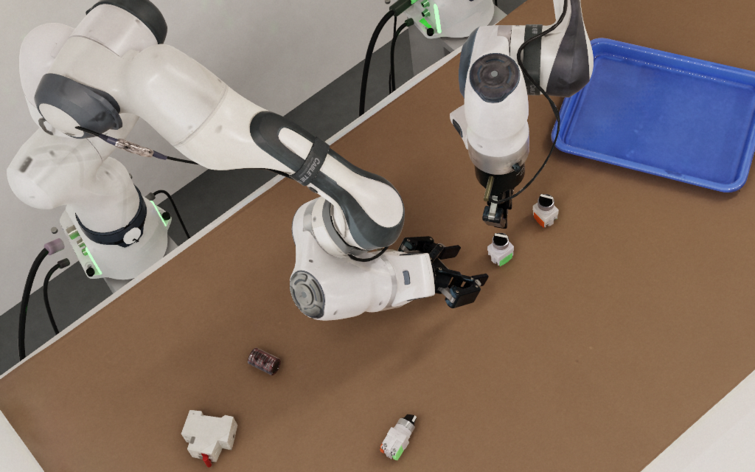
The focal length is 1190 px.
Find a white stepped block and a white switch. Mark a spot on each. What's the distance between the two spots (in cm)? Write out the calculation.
White stepped block: pixel (211, 443), depth ≈ 183.4 cm
White switch: pixel (397, 434), depth ≈ 181.4 cm
Offset in the image plane ≈ 28.7 cm
Depth offset = 183.4 − 181.4 = 2.0 cm
Straight-line distance = √(offset in the image plane² + depth offset²) = √(28.7² + 2.0²) = 28.8 cm
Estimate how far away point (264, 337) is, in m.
1.961
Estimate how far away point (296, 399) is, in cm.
189.9
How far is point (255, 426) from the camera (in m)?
1.881
